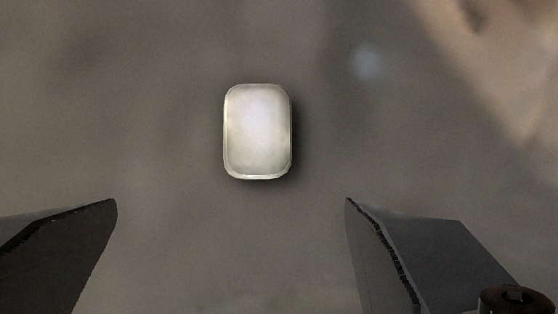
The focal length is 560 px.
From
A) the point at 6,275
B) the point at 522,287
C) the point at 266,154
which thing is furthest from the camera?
the point at 266,154

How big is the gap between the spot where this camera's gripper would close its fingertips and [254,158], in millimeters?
29

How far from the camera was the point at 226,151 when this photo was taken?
0.140 metres

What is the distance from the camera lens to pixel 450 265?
62 mm

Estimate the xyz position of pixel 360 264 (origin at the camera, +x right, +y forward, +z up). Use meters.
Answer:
(0.013, 0.091, -0.017)

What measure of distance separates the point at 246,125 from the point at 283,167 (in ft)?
0.046

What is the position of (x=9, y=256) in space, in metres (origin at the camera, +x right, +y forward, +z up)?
(-0.032, 0.068, -0.012)

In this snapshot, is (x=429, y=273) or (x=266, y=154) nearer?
(x=429, y=273)

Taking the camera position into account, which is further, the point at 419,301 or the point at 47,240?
the point at 47,240

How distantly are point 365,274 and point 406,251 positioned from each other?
0.066ft

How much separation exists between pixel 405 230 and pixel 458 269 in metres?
0.012

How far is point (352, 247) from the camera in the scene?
0.100 meters

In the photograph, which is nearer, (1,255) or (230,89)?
(1,255)

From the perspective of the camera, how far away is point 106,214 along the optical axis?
10.6 centimetres

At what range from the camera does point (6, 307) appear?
0.067 m

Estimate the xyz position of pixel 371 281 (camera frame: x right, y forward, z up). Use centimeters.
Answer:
(1.3, 7.9, -1.8)

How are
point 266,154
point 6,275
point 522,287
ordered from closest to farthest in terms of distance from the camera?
1. point 522,287
2. point 6,275
3. point 266,154

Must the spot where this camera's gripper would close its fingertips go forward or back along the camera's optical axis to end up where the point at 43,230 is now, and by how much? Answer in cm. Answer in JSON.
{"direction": "back", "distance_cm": 3.5}

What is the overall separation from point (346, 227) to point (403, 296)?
0.166 ft

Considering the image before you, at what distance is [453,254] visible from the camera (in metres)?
0.065

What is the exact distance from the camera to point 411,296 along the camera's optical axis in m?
0.057

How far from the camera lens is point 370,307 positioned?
8.0cm

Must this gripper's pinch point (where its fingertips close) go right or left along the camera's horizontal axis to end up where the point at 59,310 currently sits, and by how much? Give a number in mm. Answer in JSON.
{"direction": "left", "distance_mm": 23}

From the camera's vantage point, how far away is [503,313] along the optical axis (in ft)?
0.140

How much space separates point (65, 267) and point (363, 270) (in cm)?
4.5

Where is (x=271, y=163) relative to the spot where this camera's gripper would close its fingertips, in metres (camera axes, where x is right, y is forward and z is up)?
(0.008, 0.027, 0.009)
